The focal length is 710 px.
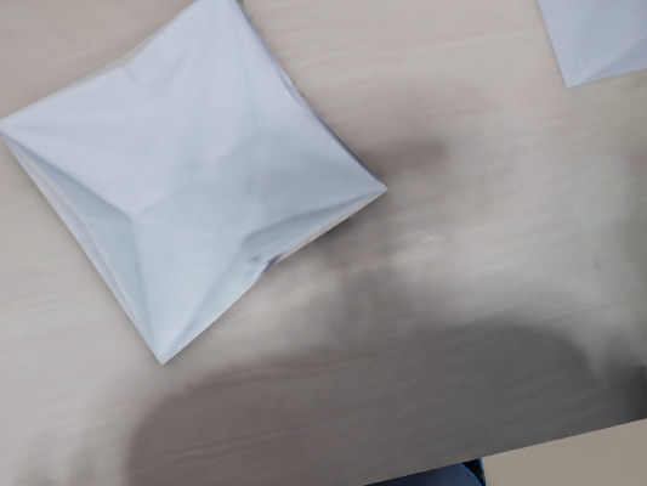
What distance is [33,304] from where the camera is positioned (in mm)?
529

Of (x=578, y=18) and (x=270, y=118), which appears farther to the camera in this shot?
(x=578, y=18)

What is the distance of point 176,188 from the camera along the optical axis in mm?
546

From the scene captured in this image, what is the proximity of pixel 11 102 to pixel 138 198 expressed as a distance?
12.9cm

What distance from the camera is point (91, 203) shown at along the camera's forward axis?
523mm

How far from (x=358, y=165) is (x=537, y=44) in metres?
0.20

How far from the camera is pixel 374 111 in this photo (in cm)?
57.4

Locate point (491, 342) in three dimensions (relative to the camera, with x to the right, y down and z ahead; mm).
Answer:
(128, 76, 541)

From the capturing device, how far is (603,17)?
601 mm

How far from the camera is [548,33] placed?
0.60 meters

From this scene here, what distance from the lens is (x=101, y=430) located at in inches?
20.20

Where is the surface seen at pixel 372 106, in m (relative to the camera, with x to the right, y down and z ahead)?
(0.039, -0.111, 0.575)

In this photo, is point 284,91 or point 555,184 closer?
point 284,91

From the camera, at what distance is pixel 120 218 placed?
0.53 m

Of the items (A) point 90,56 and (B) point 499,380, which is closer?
(B) point 499,380

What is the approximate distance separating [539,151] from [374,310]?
0.622 ft

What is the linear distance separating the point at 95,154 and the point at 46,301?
11.4cm
